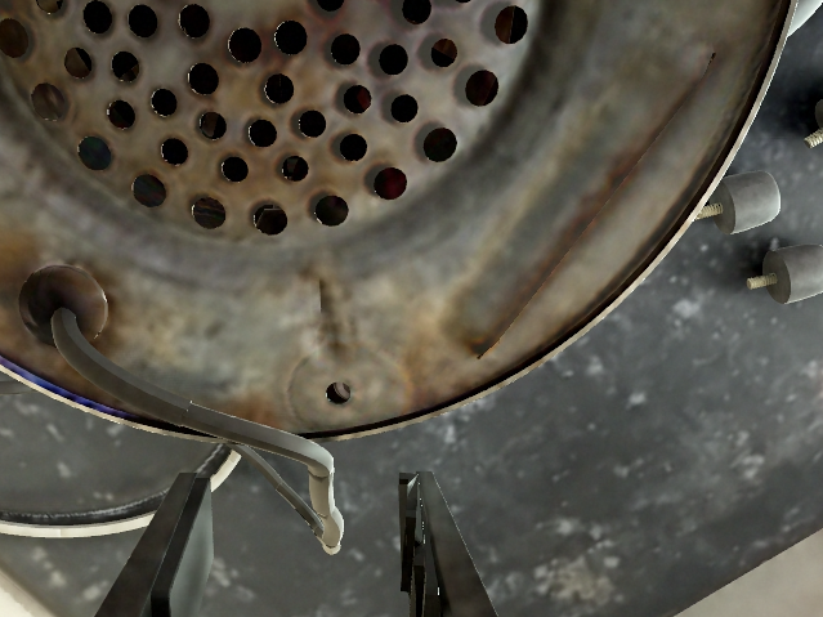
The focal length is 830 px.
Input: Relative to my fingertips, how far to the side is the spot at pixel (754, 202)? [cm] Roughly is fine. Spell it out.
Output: fifteen centimetres to the right
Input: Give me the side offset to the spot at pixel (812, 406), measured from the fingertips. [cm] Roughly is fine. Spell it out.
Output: twenty centimetres to the right
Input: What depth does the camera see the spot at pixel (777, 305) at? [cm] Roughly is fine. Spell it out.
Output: thirty-two centimetres
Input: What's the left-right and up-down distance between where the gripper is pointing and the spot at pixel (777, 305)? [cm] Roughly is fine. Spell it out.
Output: eighteen centimetres to the right, two centimetres up
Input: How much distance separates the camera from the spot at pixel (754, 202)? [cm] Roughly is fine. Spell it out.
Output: twenty-nine centimetres
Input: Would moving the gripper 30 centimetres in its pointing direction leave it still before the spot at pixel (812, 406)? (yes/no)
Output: no
